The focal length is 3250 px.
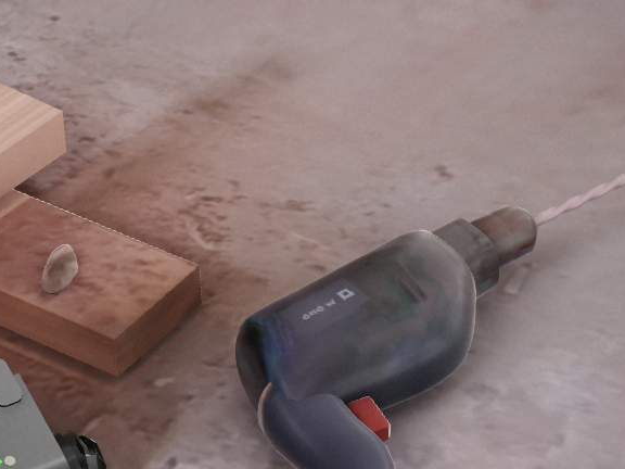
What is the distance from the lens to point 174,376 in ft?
6.161

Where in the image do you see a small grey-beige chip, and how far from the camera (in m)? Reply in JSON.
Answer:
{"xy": [62, 262], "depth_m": 1.912}

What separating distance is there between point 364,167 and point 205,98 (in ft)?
0.430

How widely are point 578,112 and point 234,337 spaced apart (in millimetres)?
308

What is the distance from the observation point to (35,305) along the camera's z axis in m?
1.889

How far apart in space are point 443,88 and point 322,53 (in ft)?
0.295

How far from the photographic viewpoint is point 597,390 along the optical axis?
1.855 m

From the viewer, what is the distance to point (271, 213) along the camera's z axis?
6.561 ft

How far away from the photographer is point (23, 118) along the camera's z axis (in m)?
1.987

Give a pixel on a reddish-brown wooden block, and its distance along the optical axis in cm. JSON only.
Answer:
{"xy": [3, 291], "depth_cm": 190.1}

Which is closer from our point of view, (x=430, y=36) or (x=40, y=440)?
(x=40, y=440)

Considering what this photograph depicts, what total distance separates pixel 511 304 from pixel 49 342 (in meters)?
0.273

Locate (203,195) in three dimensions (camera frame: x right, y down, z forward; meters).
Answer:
(-0.068, -0.024, 2.017)

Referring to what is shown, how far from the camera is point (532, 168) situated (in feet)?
6.652

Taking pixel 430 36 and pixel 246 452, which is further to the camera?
pixel 430 36

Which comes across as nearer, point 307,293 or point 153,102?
point 307,293

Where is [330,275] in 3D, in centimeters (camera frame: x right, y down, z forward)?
(1.0, 2.3, 185.4)

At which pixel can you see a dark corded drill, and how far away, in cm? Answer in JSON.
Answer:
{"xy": [362, 351], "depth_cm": 180.9}

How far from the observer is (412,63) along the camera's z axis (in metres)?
2.127

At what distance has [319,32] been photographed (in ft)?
7.090
